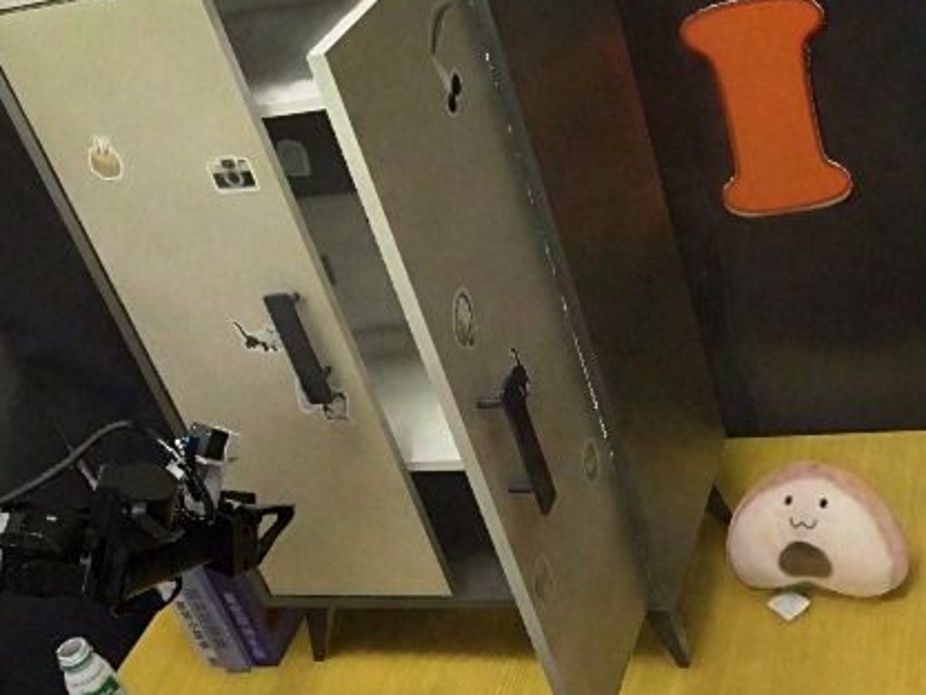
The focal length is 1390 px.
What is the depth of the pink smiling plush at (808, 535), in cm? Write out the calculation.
True span: about 21.5 cm
Edge pixels: (728, 557), (894, 512)
Span in pixels = sqrt((894 - 728)^2 + (557 - 512)^2) = 172 px
Distance = focal length * true span / span in pixels = 1390 * 21.5 / 172 = 173.8 cm
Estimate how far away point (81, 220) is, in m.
1.473
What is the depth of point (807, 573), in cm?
168.2
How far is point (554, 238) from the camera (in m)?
1.322
